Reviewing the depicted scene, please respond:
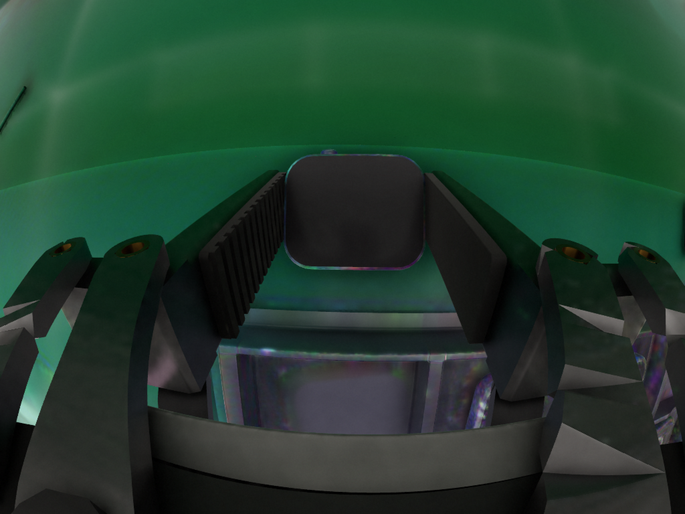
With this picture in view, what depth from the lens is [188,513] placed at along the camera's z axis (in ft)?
0.048

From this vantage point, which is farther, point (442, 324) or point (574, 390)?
point (442, 324)

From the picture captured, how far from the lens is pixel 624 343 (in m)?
0.021

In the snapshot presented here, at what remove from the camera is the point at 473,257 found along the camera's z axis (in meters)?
0.057

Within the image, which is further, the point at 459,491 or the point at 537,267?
the point at 537,267

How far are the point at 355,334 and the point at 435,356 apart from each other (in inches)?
1.25

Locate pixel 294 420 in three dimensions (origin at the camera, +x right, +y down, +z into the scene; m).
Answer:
(-0.022, 0.073, 0.127)

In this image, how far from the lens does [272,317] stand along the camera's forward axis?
0.124 metres

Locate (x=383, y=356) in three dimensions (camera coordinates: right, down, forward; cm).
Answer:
(1.4, 3.5, 10.6)

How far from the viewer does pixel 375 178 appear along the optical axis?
0.101 m

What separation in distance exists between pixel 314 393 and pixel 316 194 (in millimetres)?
82

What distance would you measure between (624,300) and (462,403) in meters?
0.106

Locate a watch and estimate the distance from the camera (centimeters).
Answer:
[359,226], 10.2 centimeters

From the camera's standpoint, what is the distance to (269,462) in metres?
0.020

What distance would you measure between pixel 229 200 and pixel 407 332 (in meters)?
0.083

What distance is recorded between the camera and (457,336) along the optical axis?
0.380 feet

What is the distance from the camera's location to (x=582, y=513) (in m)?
0.010

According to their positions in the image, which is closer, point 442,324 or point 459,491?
point 459,491
